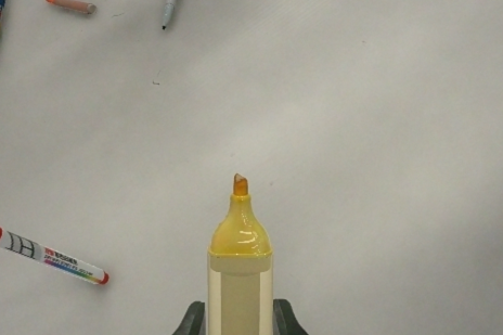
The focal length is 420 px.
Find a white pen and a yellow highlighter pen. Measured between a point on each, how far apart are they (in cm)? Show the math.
White pen: pixel (76, 265), depth ~ 28.4 cm
Yellow highlighter pen: pixel (228, 250), depth ~ 14.5 cm
Offset across the image ~ 11.5 cm
Depth offset = 28.4 - 14.5 = 13.9 cm
Distance = sqrt(offset across the image**2 + depth offset**2) = sqrt(11.5**2 + 13.9**2) = 18.0 cm
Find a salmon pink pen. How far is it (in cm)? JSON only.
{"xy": [71, 4], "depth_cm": 51.7}
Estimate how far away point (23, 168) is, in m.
0.413
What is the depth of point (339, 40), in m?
0.351
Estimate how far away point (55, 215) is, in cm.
36.7
